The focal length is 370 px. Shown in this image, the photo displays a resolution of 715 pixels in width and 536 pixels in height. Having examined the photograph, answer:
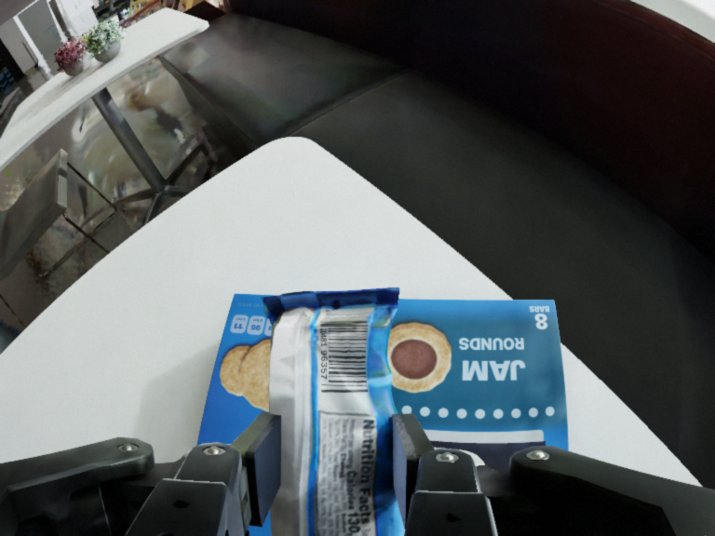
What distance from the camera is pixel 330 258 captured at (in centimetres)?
27.9

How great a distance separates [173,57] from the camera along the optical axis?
4.433 feet

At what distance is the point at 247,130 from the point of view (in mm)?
860

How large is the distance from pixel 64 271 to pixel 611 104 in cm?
213.7

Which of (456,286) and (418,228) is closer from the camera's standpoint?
(456,286)

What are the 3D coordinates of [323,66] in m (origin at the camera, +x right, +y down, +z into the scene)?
(-0.102, -0.602, 0.974)

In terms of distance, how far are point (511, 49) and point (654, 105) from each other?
0.326 metres

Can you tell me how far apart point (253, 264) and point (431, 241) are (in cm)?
14.2

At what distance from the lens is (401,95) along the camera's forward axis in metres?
0.828

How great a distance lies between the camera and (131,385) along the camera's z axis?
0.786 feet

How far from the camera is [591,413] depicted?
18.7cm

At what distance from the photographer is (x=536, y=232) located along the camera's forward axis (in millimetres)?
563

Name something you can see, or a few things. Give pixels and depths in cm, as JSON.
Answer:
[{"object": "chair", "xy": [34, 208], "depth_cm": 96.2}, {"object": "green plant", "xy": [107, 46], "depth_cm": 72.9}, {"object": "dark red plant", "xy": [76, 55], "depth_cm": 76.6}]

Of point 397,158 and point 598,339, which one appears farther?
point 397,158

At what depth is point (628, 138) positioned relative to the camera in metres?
0.528

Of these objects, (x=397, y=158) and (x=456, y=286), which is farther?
(x=397, y=158)

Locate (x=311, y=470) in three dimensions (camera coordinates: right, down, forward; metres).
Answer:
(-0.014, 0.062, 0.099)

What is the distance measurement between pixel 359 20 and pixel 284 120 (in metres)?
0.448
